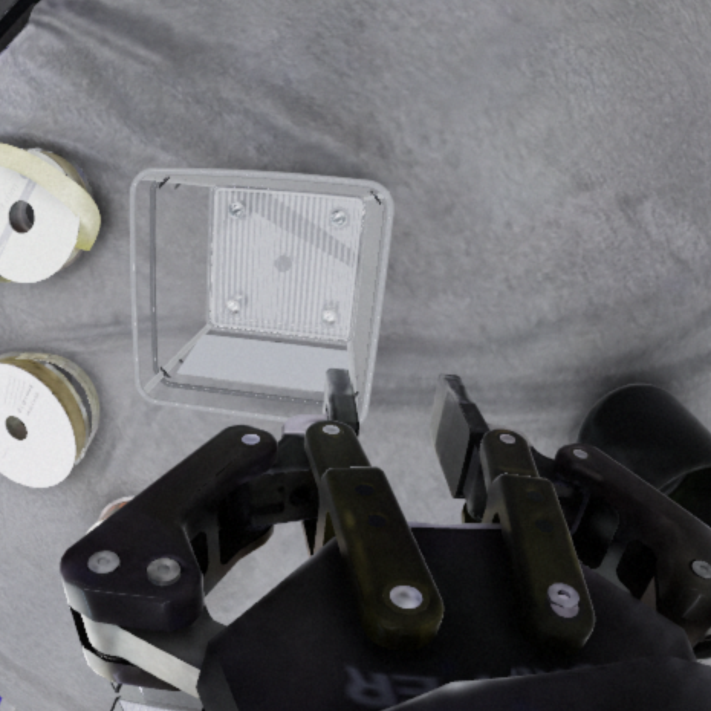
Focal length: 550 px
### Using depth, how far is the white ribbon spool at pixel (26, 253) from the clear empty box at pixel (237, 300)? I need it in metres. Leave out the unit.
0.137

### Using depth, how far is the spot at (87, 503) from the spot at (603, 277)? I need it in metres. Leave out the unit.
0.387

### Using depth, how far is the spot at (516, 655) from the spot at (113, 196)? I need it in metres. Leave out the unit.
0.310

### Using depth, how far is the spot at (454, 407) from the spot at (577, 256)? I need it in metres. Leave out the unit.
0.182

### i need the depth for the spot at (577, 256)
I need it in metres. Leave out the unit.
0.291

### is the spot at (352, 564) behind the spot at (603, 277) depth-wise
no

